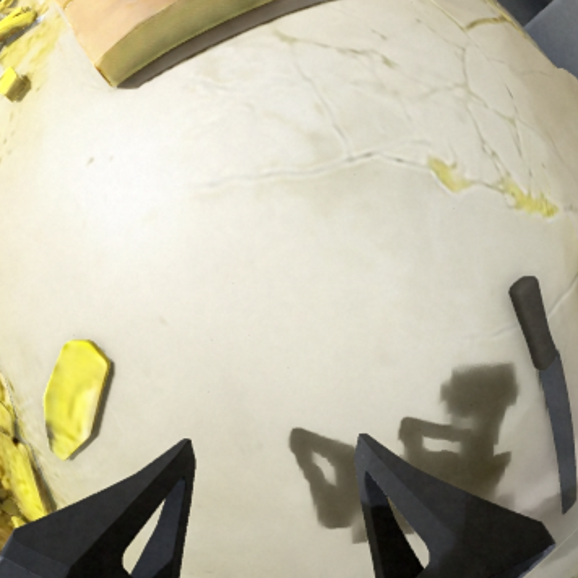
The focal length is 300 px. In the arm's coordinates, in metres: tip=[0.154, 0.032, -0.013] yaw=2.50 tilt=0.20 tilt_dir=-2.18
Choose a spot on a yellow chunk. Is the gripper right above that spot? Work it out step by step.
Yellow chunk: pixel (73, 405)
Spot straight below the gripper: (276, 389)
Gap right in the image: about -0.136 m
Gap up in the image: about -0.020 m
Image right, in the arm's axes = (cos(yaw), sin(yaw)) = (cos(2.50), sin(2.50)) = (-0.801, 0.598)
Image up, in the arm's axes = (-sin(yaw), cos(yaw)) = (-0.598, -0.801)
Move = gap right * image right + gap up * image up = -0.136 * (-0.801, 0.598) + (-0.020) * (-0.598, -0.801) = (0.121, -0.065) m
Target = tip + move = (0.154, 0.032) + (0.121, -0.065) = (0.275, -0.033) m
Length of the move = sqrt(0.121^2 + (-0.065)^2) = 0.137 m
Lined up (within 0.02 m)? 0.137 >= 0.02, so no
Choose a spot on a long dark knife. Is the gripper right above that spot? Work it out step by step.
Long dark knife: pixel (544, 358)
Spot straight below the gripper: (276, 389)
Gap right in the image: about 0.186 m
Gap up in the image: about 0.015 m
Image right, in the arm's axes = (cos(yaw), sin(yaw)) = (cos(2.50), sin(2.50)) = (-0.801, 0.598)
Image up, in the arm's axes = (-sin(yaw), cos(yaw)) = (-0.598, -0.801)
Move = gap right * image right + gap up * image up = 0.186 * (-0.801, 0.598) + 0.015 * (-0.598, -0.801) = (-0.158, 0.099) m
Target = tip + move = (0.154, 0.032) + (-0.158, 0.099) = (-0.004, 0.131) m
Length of the move = sqrt((-0.158)^2 + 0.099^2) = 0.186 m
Lined up (within 0.02 m)? 0.186 >= 0.02, so no
